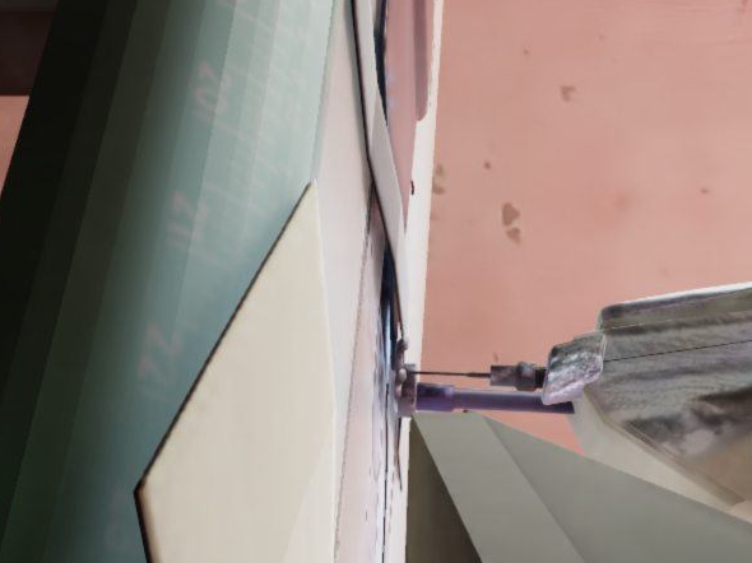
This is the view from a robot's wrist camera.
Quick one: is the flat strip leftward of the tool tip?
no

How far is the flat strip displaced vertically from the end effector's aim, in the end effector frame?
Moving 0.7 in up aligns it.

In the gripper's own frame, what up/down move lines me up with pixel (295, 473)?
For the arm to point straight at pixel (295, 473), its up/down shift in the gripper frame is 0.5 in down.

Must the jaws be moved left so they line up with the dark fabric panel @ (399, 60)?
no

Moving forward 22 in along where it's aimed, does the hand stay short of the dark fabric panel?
no

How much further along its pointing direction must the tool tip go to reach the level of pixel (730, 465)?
Estimated 8.0 in.

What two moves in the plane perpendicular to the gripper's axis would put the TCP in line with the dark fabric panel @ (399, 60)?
It's 2.0 in right and 2.1 in up in the gripper's frame.

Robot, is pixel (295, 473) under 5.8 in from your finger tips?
yes

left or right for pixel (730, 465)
Looks like right.

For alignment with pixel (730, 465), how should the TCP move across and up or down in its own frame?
The sideways and vertical offset from the gripper's axis to pixel (730, 465) is 5.5 in right and 2.3 in down.

